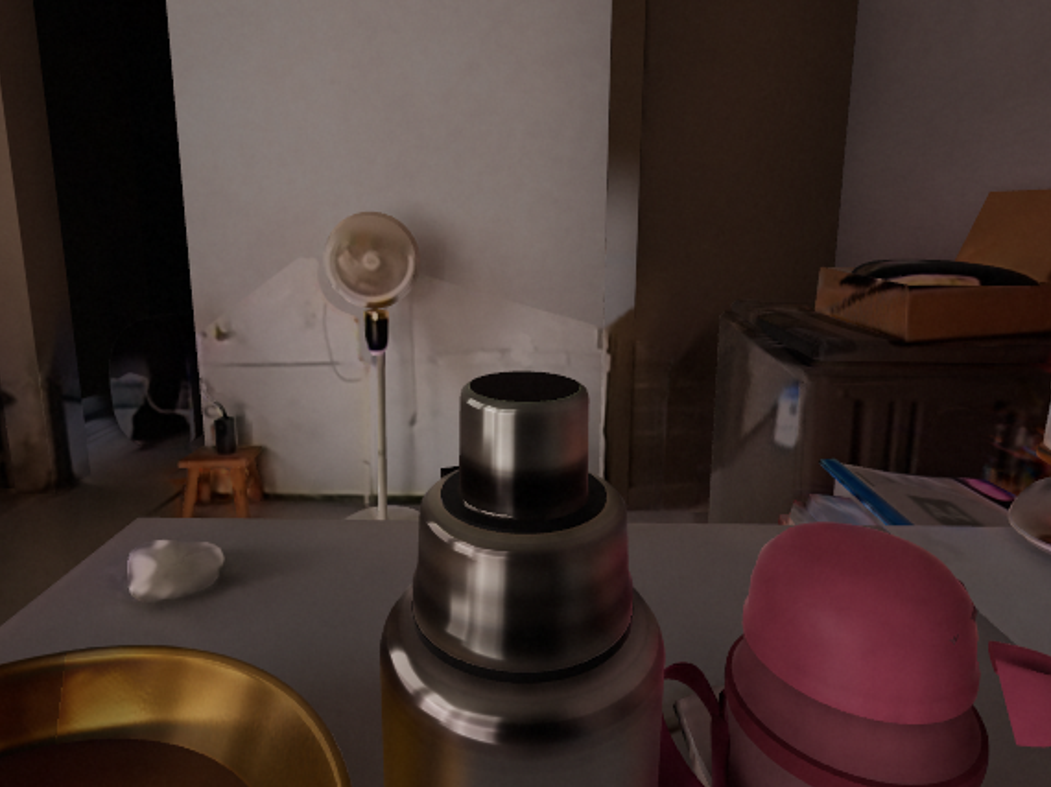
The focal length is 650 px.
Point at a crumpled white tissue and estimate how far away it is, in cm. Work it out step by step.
Position in the image: (146, 581)
Edge pixels: (176, 540), (176, 598)
Span in the image = 598 - 540 = 58 px
Actual span ~ 4.9 cm
Distance from the camera = focal length * actual span / span in the image = 650 * 4.9 / 58 = 54.9 cm
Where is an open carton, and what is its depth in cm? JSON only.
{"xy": [1035, 270], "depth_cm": 117.6}
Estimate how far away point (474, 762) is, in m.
0.164
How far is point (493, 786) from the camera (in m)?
0.164
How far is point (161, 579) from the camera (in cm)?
54.6
